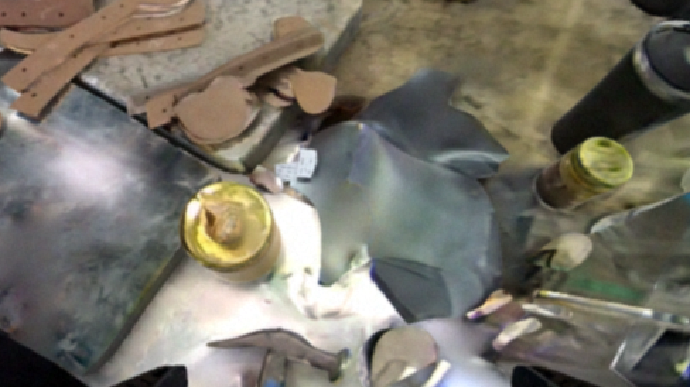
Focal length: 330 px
**Question:** Where along the depth axis is the dark grey leather sheet at <423, 153>, counting from the camera?
**Answer:** Roughly 16.1 inches

**Question:** Judge whether the dark cutting mat at <84, 229> lies more than 20 inches away from the camera. True or false?
**Answer:** False

**Question:** does the black cylinder at <686, 54> sit closer to the lens than the jar lid at <219, 215> does
True or false?
**Answer:** False

**Question:** Estimate the distance from the camera to the surface at <78, 278>.
**Answer:** Roughly 11.9 inches

**Question:** Say the depth of the surface at <126, 270>.
**Answer:** Roughly 12.2 inches

**Question:** What is the distance between the camera and the surface at <455, 319>?
**Answer:** Roughly 13.8 inches

